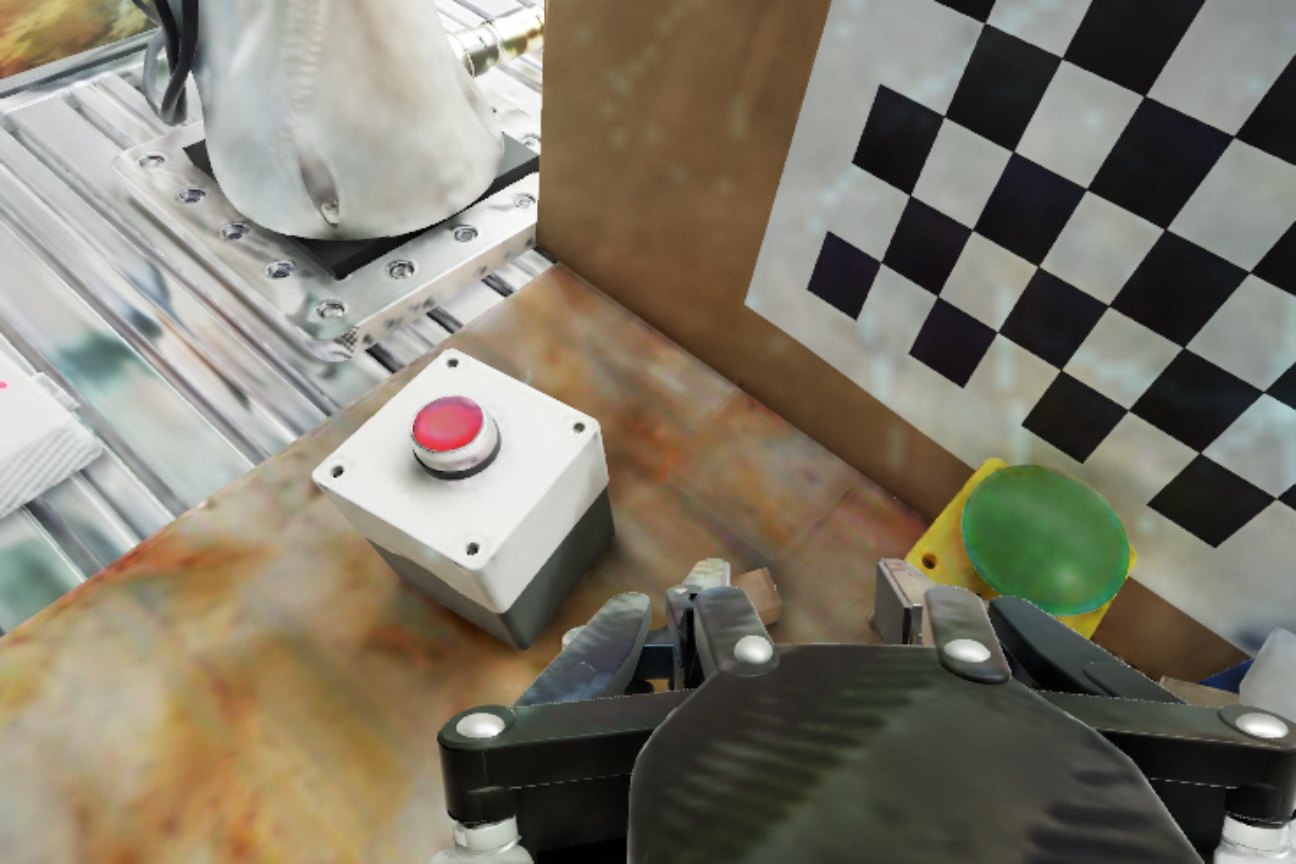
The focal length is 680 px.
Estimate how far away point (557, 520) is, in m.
0.259
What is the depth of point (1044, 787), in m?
0.070
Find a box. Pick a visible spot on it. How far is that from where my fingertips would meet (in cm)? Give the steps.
Where the fingertips would meet: at (802, 586), depth ≈ 20.0 cm
Box: at (424, 478), depth ≈ 23.8 cm
Ahead = object depth - fingertip depth = 23.8 - 20.0 = 3.8 cm
Right of the fingertips ≈ -12.9 cm
Down from the fingertips ≈ -3.3 cm
Straight-line distance = √(ahead² + right² + down²) = √(3.8² + (-12.9)² + (-3.3)²) = 13.8 cm
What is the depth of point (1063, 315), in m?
0.259
